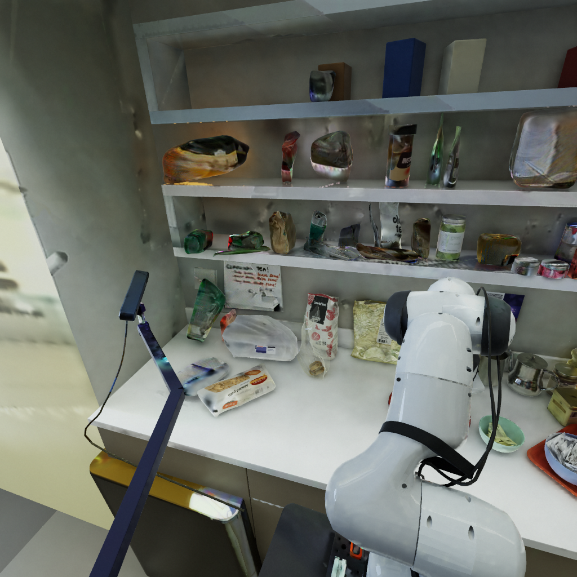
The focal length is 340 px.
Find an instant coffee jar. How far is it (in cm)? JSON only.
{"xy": [403, 158], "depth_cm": 99.3}
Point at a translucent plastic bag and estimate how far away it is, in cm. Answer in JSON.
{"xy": [272, 345], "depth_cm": 139.0}
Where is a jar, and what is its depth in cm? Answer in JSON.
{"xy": [449, 251], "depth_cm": 109.2}
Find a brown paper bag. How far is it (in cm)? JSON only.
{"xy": [283, 240], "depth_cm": 119.6}
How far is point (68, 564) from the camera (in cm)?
157.3
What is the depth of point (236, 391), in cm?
118.3
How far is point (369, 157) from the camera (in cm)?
117.2
